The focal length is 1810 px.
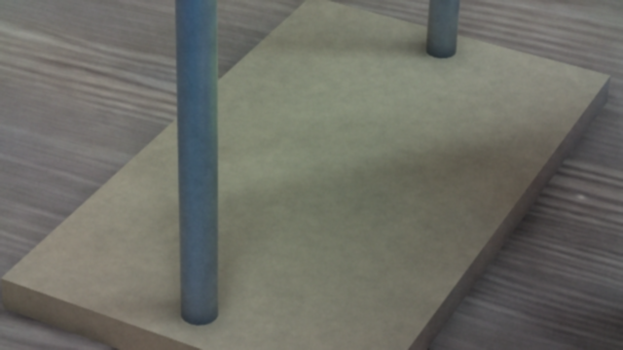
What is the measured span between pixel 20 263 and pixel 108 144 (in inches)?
3.72

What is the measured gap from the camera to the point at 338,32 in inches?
28.41

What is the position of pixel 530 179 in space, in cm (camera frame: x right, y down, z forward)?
(7.7, 0.2, 63.8)

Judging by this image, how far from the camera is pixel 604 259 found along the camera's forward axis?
0.62 m

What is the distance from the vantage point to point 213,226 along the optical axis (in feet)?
1.79

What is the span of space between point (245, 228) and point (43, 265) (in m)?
0.07

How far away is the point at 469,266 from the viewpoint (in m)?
0.59

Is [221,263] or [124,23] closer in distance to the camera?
[221,263]

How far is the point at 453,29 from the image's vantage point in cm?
70.1

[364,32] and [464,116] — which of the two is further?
[364,32]

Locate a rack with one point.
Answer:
(412, 163)

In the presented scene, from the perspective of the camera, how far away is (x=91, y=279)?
58.3 centimetres

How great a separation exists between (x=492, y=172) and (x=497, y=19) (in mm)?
136

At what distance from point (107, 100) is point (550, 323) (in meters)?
0.20

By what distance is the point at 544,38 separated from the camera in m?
0.75

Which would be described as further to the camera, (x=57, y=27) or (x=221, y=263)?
(x=57, y=27)

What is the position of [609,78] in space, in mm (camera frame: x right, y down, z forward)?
(115, -37, 699)

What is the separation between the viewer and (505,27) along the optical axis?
29.69 inches
